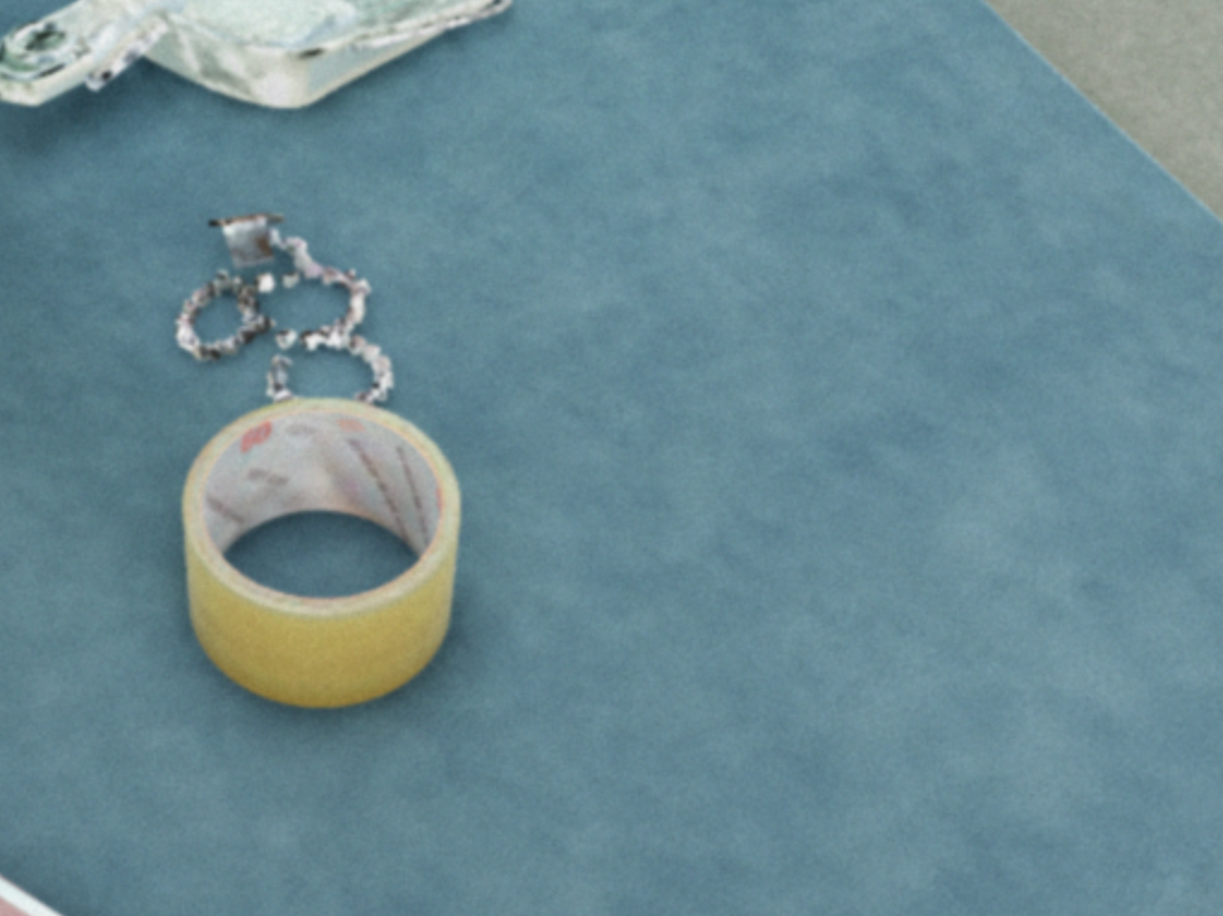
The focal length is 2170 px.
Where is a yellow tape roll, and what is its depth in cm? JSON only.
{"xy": [243, 471], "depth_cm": 73.0}
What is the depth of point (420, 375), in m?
0.801
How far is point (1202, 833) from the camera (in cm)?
69.7
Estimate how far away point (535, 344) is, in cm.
81.1
